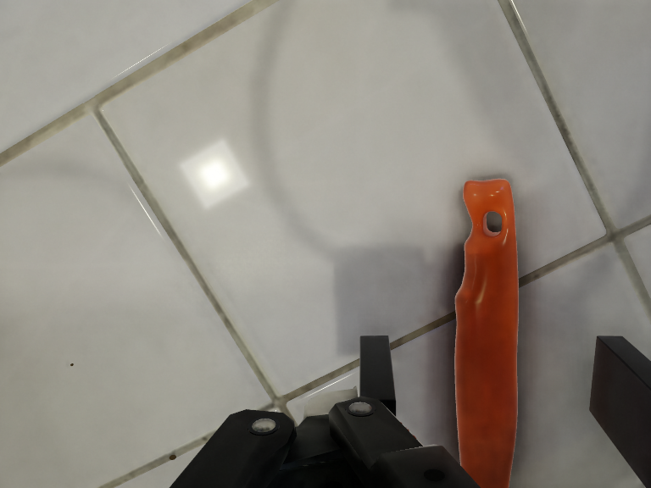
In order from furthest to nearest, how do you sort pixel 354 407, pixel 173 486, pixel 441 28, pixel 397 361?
pixel 397 361 → pixel 441 28 → pixel 354 407 → pixel 173 486

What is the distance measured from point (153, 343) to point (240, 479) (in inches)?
4.04

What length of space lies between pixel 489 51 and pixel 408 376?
0.097 m

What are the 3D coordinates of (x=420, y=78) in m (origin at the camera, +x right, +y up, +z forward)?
(0.026, 0.045, 0.173)

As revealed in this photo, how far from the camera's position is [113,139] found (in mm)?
181

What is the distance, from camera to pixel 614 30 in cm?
16.8

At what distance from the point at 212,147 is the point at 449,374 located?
3.84 inches

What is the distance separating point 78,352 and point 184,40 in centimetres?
10.0

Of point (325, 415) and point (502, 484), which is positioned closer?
point (325, 415)

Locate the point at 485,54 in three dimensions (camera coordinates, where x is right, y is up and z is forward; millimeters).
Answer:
(43, 51, 171)

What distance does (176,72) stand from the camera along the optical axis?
0.175 metres

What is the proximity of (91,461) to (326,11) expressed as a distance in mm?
158

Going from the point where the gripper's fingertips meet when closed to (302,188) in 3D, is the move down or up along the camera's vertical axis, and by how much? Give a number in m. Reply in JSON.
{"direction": "up", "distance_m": 0.048}

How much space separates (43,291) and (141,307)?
0.098 ft

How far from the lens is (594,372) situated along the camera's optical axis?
16.3 centimetres

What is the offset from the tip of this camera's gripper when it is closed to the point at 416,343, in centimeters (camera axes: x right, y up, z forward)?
(-1.6, 0.2, 2.2)

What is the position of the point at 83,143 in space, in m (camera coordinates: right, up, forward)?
(-0.069, 0.029, 0.181)

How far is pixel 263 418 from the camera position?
0.390ft

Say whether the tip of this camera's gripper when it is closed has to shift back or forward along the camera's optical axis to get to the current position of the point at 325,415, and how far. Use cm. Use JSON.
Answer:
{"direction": "back", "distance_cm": 4.0}

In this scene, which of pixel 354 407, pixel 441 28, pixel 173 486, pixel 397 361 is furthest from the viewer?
pixel 397 361

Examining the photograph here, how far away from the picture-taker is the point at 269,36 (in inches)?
6.77

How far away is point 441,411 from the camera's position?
197mm

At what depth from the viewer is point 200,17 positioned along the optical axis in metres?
0.171

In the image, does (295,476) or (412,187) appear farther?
(412,187)

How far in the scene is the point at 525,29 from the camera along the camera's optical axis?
169mm

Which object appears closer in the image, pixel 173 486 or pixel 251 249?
pixel 173 486

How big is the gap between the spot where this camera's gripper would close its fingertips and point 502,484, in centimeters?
4.2
